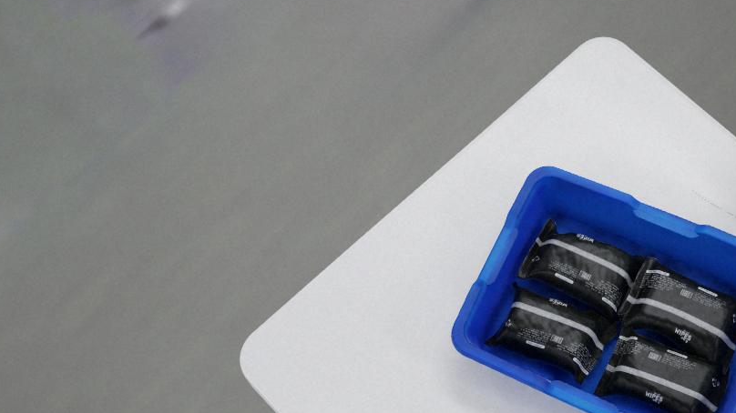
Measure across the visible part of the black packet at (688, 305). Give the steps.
Real span ≈ 7.2 cm
Edges: (672, 340), (699, 283)
Span in the image = √((699 - 672)² + (340 - 283)²) = 63 px
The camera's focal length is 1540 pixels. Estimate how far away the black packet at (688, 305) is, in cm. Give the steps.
Distance = focal length · real span / span in the image = 1540 · 7.2 / 63 = 176.0 cm
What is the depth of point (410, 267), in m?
1.764
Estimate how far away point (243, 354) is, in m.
1.745
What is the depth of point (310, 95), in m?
2.702
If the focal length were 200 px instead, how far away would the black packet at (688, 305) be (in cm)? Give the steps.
Distance = focal length · real span / span in the image = 200 · 7.2 / 63 = 22.9 cm
